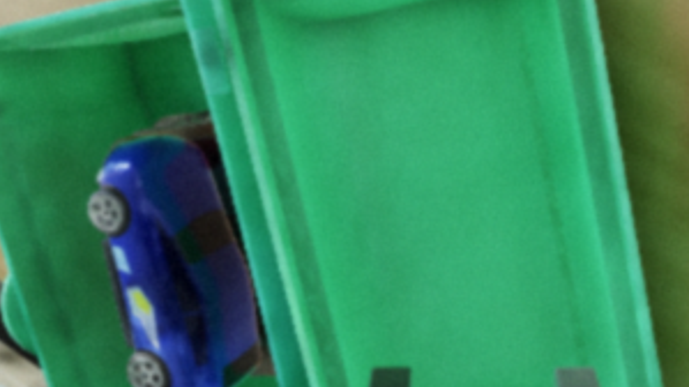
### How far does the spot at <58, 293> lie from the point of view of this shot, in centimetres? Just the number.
26.5

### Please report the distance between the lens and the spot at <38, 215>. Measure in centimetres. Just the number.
26.1

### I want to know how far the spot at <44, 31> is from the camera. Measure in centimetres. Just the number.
24.1

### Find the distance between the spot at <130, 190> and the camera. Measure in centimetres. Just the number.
23.3

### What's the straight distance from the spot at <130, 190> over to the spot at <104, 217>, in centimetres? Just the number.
1.0

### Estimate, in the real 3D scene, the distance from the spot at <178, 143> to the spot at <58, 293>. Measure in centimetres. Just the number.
5.4

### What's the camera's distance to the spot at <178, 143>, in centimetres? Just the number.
24.8

